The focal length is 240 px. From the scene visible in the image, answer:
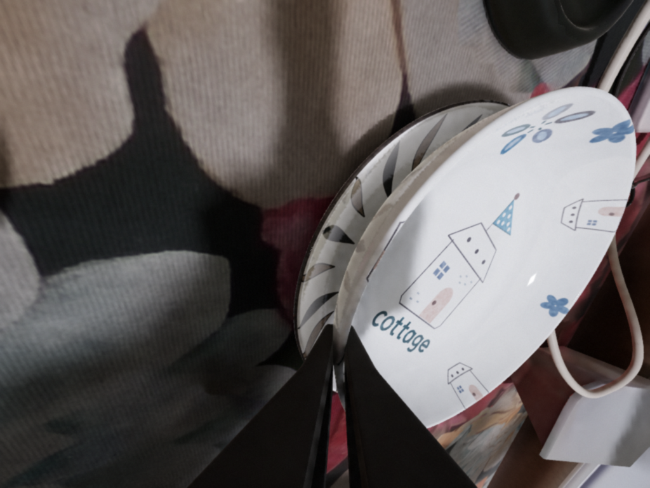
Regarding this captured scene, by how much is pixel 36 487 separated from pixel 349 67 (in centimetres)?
26.9

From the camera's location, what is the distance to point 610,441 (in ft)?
1.064

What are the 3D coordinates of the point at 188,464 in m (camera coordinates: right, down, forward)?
(-0.096, 0.154, 0.168)

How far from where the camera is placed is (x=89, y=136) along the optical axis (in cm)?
8.5

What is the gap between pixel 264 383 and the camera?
0.549ft

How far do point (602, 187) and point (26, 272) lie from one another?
0.268 metres

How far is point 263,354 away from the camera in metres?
0.157

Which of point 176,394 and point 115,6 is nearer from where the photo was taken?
point 115,6

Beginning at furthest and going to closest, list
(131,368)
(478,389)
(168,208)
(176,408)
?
(478,389) → (176,408) → (131,368) → (168,208)

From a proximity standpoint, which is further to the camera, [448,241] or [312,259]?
[448,241]

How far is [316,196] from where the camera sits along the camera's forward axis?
0.422ft

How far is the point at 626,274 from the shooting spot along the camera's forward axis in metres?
0.374

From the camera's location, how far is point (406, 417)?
0.051 metres

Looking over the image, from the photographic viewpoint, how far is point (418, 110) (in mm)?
133

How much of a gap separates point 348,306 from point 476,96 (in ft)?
0.504

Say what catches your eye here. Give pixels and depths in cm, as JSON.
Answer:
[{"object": "white cottage plate", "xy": [447, 282], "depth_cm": 14.6}, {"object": "white power cord", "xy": [636, 361], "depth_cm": 25.2}]

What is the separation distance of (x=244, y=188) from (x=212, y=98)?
3.6cm

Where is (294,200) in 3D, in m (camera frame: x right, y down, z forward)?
(-0.016, -0.023, 0.124)
